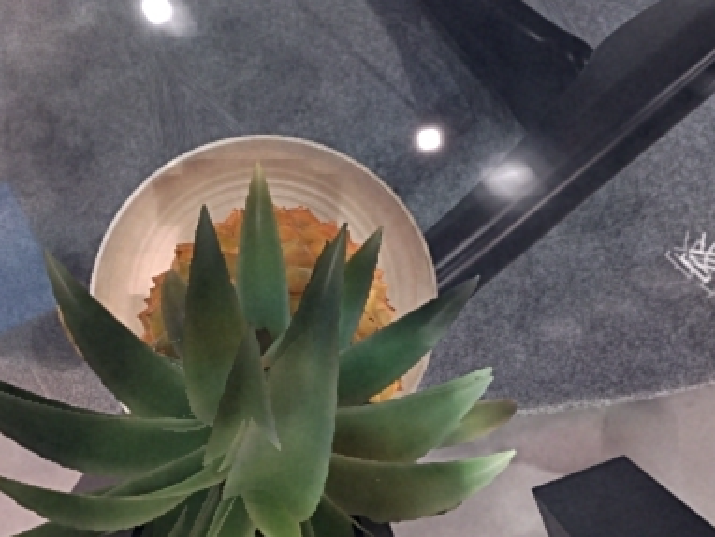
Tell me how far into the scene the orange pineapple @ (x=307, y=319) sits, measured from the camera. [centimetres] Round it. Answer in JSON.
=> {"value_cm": 6}
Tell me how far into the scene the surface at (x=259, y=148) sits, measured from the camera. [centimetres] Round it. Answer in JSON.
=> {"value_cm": 27}
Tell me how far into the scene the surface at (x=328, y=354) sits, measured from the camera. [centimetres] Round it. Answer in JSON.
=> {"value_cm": 6}
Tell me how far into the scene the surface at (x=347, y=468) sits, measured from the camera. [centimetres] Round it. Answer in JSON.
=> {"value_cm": 10}
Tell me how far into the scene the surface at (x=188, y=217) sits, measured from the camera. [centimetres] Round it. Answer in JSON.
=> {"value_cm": 28}
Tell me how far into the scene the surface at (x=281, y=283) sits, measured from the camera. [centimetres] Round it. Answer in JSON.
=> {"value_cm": 11}
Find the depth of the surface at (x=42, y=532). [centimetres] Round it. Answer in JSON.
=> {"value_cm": 8}
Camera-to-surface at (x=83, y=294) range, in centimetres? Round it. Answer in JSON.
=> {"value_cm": 7}
